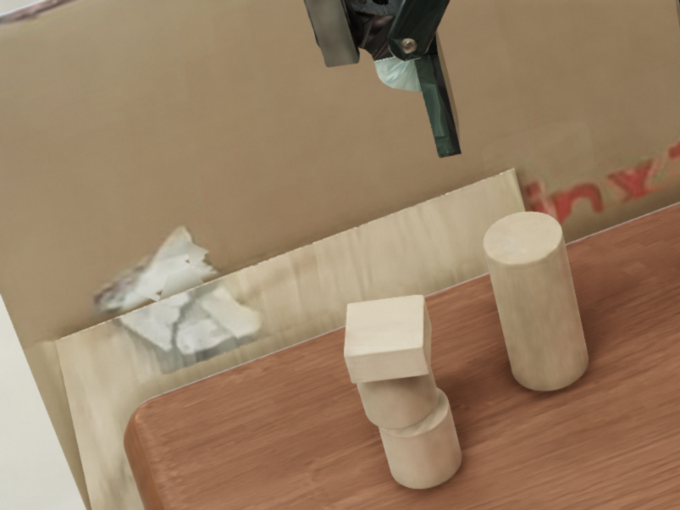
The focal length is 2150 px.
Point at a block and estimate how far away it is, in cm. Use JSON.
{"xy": [391, 325], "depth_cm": 79.4}
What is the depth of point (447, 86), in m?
0.646
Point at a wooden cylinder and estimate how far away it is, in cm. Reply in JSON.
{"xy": [548, 311], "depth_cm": 84.1}
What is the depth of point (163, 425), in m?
0.890
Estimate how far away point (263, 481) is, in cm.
85.5
